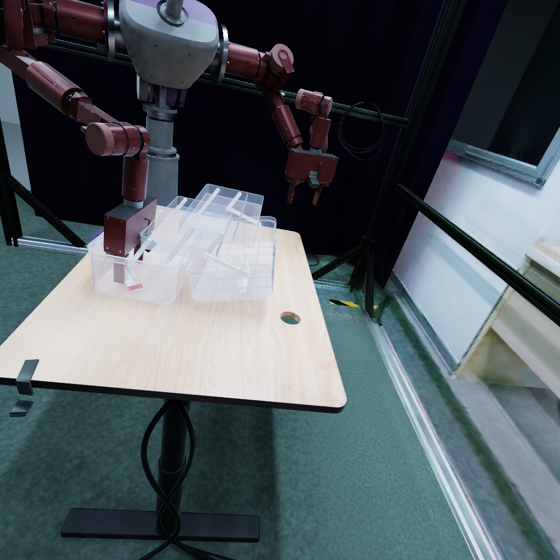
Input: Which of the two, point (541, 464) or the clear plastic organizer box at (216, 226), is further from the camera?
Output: point (541, 464)
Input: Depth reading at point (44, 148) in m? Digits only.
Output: 2.06
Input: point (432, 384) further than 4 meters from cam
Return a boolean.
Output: false
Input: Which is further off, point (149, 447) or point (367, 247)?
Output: point (367, 247)
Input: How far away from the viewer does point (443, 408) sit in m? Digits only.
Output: 1.49
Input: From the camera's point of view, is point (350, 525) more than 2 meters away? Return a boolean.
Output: false
